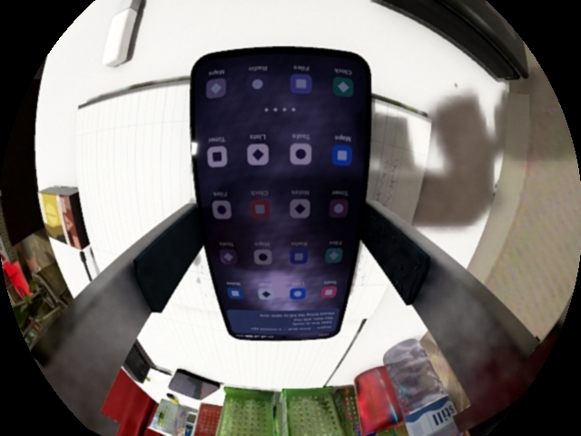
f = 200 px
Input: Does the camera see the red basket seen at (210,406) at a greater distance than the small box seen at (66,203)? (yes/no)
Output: Yes
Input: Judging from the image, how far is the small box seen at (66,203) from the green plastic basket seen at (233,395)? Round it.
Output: Roughly 36 centimetres.
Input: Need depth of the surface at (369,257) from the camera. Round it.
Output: 14 centimetres, roughly.
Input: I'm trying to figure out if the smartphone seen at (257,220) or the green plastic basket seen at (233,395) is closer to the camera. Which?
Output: That would be the smartphone.
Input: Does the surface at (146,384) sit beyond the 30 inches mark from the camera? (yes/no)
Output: No
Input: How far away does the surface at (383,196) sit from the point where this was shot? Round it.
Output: Around 13 centimetres.
